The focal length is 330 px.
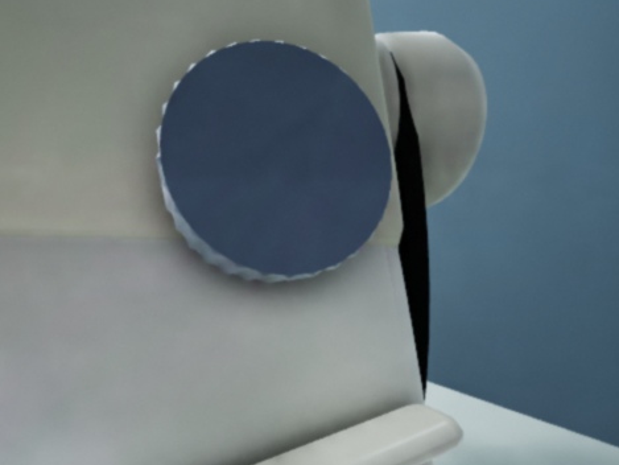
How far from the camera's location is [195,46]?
8.7cm

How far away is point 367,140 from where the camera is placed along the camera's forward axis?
7.7cm

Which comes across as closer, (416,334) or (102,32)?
(102,32)

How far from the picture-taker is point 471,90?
5.19 inches

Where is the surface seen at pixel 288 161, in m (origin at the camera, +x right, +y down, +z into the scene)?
(-0.004, -0.014, 0.069)

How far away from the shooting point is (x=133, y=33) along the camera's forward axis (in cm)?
8.2

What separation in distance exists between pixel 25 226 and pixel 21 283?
0.01m

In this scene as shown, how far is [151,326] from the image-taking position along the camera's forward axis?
0.231 ft

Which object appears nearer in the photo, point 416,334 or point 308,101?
point 308,101

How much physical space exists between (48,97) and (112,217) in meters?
0.03

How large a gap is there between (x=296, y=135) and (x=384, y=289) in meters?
0.05

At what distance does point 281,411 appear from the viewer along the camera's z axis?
0.251ft

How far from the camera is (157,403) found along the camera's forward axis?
2.65 inches

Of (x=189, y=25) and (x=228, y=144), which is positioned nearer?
(x=228, y=144)

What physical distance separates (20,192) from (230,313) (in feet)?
0.17

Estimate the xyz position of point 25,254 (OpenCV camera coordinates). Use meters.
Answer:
(-0.061, 0.005, 0.065)

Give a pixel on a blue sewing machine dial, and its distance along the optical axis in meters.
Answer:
(308, 201), 0.069 meters

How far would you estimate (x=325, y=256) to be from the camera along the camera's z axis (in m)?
0.07
